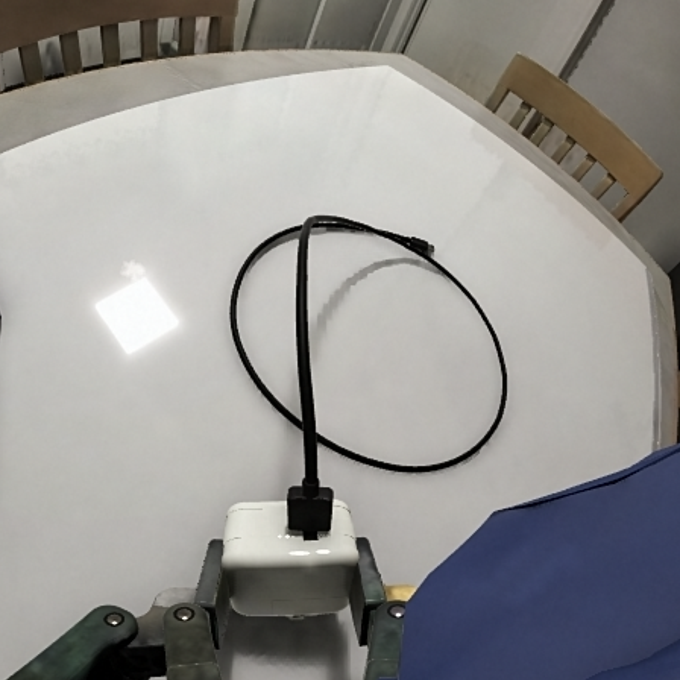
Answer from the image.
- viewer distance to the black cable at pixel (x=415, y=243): 12.8in
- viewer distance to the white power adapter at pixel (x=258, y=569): 4.5in
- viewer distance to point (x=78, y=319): 7.4in
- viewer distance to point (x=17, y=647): 3.9in
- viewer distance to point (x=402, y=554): 7.5in
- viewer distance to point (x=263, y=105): 15.0in
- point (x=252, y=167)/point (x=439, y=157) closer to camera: Point (x=252, y=167)
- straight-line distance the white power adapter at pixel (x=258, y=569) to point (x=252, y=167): 11.6in
